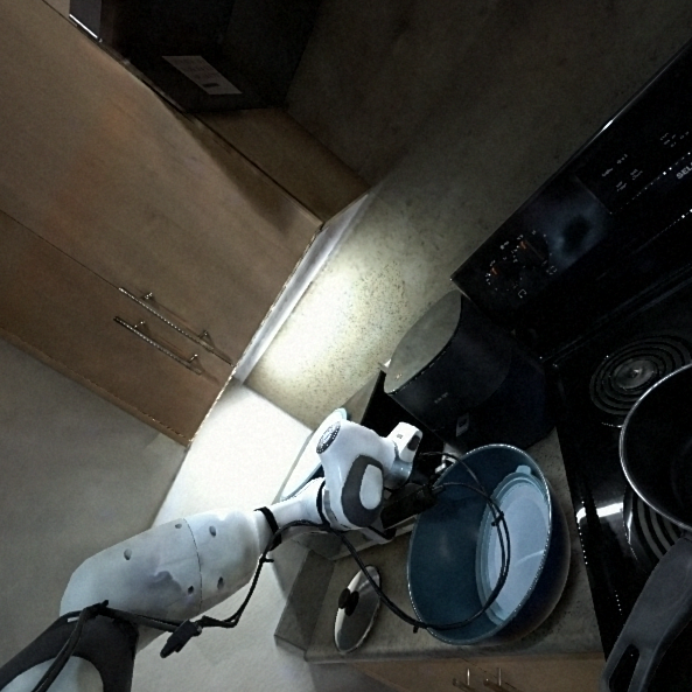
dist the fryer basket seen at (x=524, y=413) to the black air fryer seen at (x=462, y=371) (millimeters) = 152
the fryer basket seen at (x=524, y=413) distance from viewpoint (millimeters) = 623
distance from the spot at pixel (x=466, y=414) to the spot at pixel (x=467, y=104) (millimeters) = 583
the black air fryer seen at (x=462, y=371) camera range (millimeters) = 619
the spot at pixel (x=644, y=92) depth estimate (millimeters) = 441
